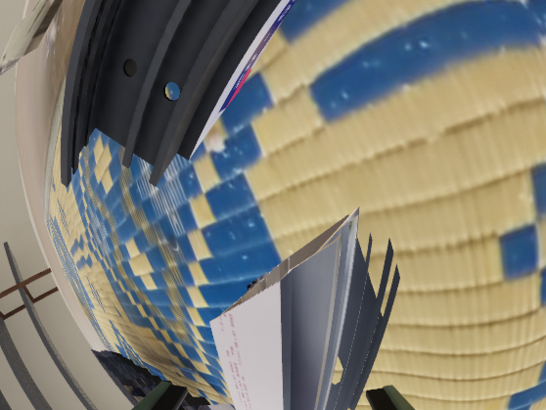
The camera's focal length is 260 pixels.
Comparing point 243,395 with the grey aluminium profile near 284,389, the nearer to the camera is the grey aluminium profile near 284,389.
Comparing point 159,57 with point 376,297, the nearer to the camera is point 159,57.
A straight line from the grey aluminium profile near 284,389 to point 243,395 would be 0.036 meters long.
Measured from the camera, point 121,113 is 0.094 meters away.
